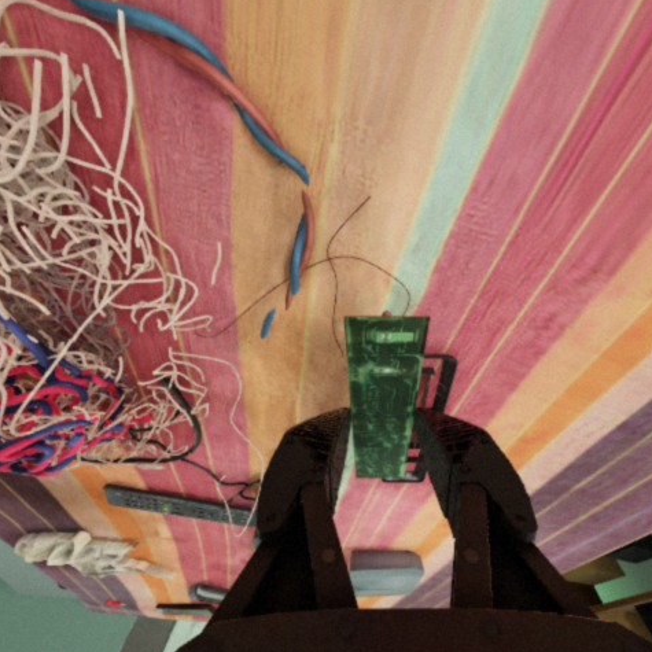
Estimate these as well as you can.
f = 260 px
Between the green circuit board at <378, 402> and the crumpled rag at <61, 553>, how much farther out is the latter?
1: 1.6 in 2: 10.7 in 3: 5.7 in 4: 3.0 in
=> 2: 10.7 in
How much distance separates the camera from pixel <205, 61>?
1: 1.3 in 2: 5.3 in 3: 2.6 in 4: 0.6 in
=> 2: 5.3 in
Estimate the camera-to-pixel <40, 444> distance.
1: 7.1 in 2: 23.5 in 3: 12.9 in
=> 1: 7.1 in
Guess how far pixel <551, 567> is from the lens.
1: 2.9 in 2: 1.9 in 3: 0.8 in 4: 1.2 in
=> 2: 1.9 in
